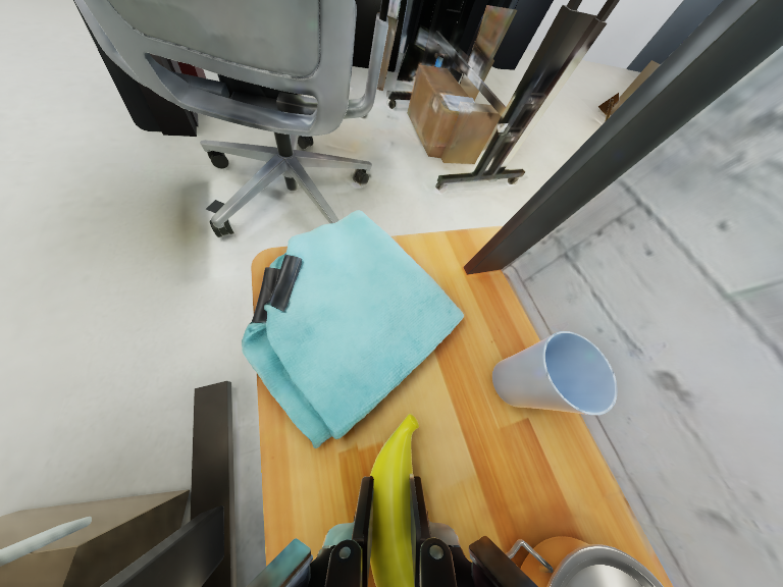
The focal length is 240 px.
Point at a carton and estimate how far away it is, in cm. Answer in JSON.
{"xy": [439, 113], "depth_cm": 114.1}
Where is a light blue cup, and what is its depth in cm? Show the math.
Location: (583, 374)
Endpoints: (552, 409), (560, 331)
Apparent size = √((560 − 552)² + (409 − 331)²) = 78 px
Real size ≈ 5.0 cm
Distance = focal length × real size ÷ apparent size = 240 × 5.0 ÷ 78 = 15.4 cm
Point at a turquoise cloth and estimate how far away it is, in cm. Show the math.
Location: (356, 317)
Endpoints: (266, 386), (405, 252)
Apparent size = √((405 − 266)² + (386 − 252)²) = 193 px
Real size ≈ 15.6 cm
Distance = focal length × real size ÷ apparent size = 240 × 15.6 ÷ 193 = 19.4 cm
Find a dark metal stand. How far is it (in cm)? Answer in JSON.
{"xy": [556, 70], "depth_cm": 85.4}
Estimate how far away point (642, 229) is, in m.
0.150
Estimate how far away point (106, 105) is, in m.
1.006
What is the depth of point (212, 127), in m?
1.073
